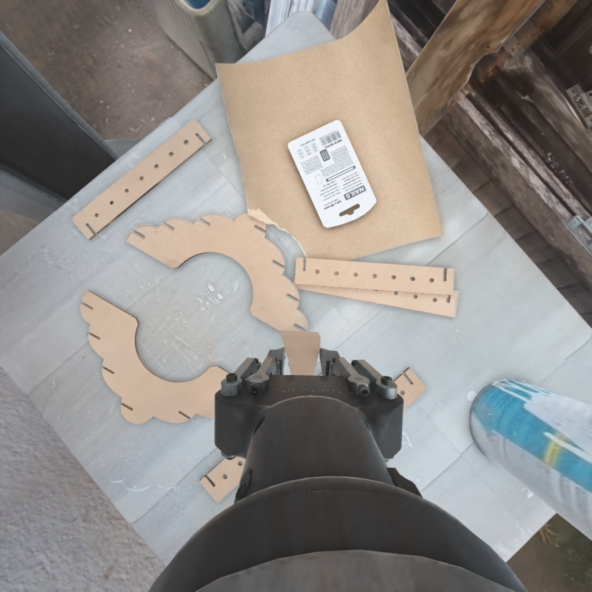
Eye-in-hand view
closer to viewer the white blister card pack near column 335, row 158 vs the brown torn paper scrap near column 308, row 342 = the brown torn paper scrap
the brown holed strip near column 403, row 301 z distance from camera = 11.3 in
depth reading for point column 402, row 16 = 18.3 in
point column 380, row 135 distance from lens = 11.4 in
